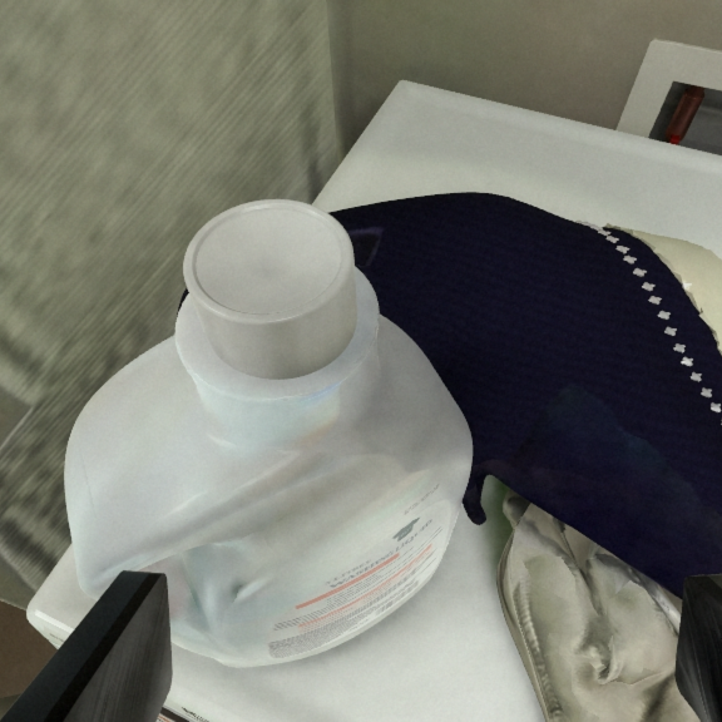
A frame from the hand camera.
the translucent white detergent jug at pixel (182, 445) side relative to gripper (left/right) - left
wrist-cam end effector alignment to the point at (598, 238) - right: 121 mm; up: 71 mm
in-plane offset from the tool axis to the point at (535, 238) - right: 75 mm; up: 70 mm
